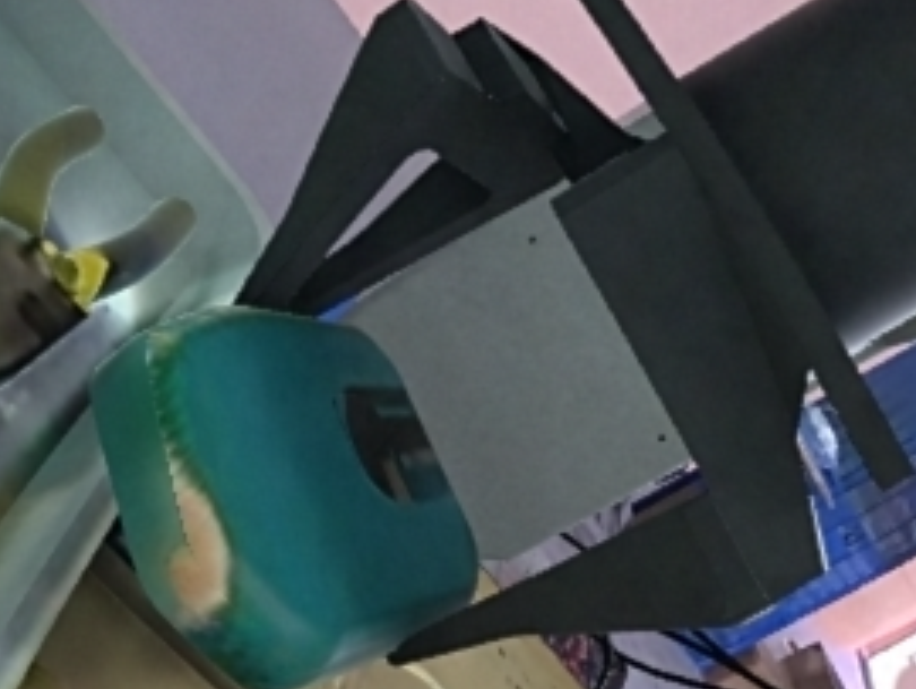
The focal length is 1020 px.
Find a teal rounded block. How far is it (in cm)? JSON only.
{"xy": [245, 487], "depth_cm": 15.7}
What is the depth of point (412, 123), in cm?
16.3
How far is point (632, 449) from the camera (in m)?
0.59
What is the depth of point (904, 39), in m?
0.14
